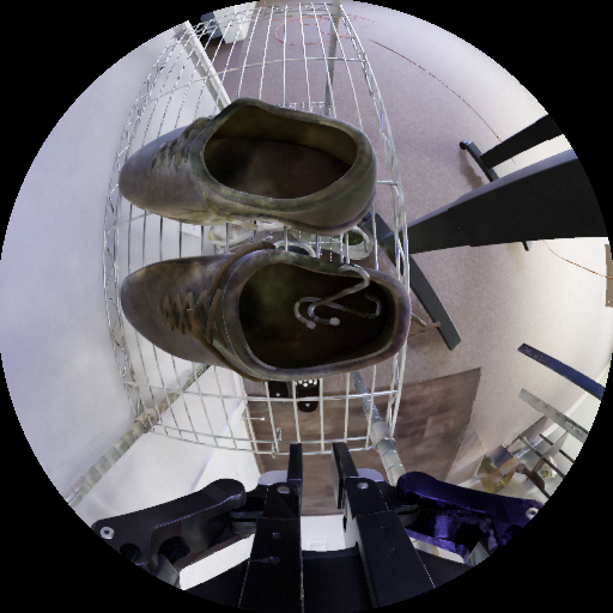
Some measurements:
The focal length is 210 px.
From the camera, how far is the box at (485, 467)? 867 millimeters
Tell me whether the shoe rack at (380, 435) is closer to the camera than the brown shoe at (265, 338). no
What is the depth value of point (320, 295)? 174 millimeters
Range to the metal hook at (311, 314)? 171 millimeters
Estimate how far from the lens point (293, 315) is. 178 millimeters
